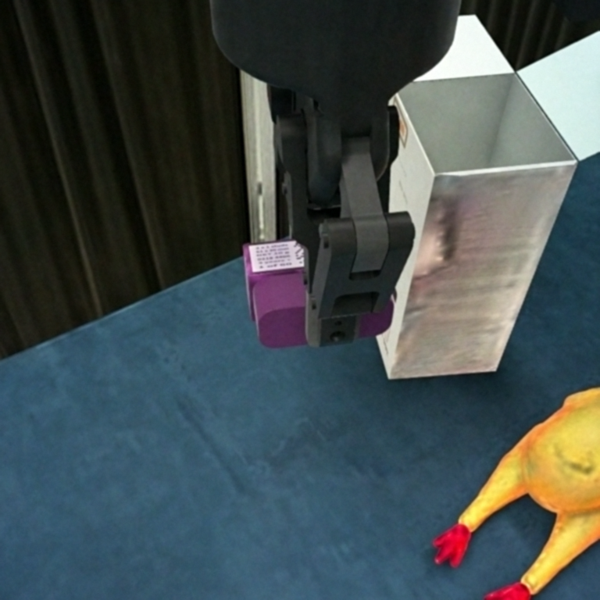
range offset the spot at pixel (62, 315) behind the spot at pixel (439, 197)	43.9 centimetres
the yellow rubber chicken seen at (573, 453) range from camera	44.2 centimetres
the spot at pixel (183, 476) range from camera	49.6 centimetres
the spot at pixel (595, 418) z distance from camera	45.5 centimetres
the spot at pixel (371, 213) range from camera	20.3 centimetres
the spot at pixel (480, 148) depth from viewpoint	52.0 centimetres
